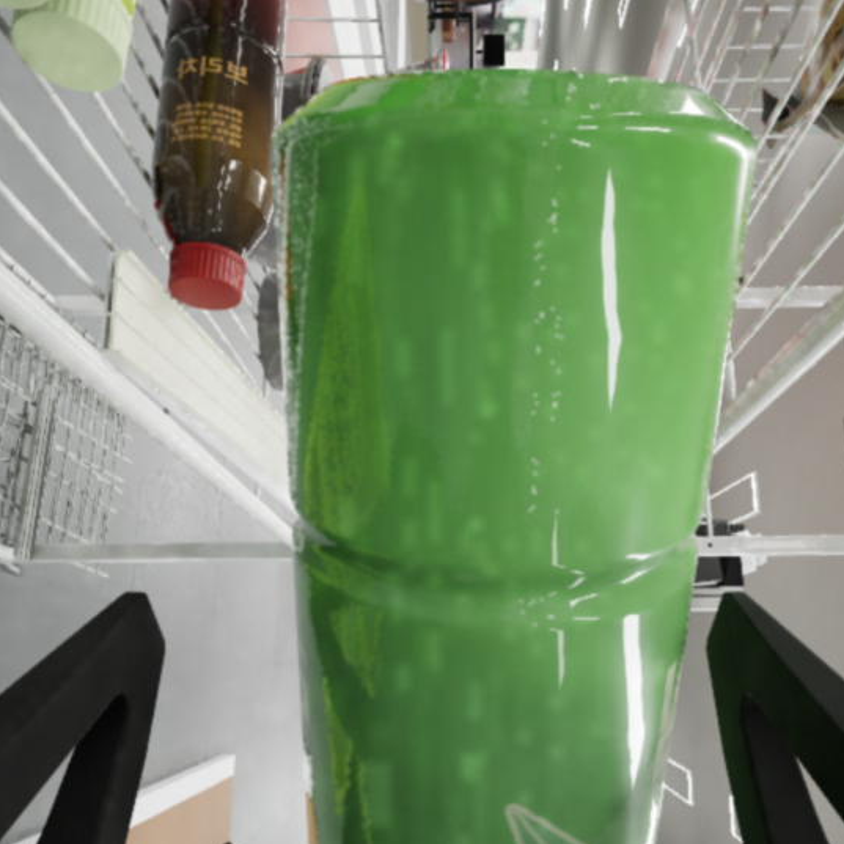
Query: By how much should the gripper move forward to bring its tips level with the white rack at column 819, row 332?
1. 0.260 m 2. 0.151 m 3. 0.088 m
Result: 2. 0.151 m
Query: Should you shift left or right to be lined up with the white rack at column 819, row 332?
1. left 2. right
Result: 2. right
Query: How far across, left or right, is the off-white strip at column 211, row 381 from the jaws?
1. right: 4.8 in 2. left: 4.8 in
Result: 2. left: 4.8 in
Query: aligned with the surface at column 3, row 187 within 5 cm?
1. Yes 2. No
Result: 2. No
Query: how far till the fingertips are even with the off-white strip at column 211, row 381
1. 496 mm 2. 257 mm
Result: 2. 257 mm
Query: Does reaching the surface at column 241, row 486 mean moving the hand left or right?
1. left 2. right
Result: 1. left
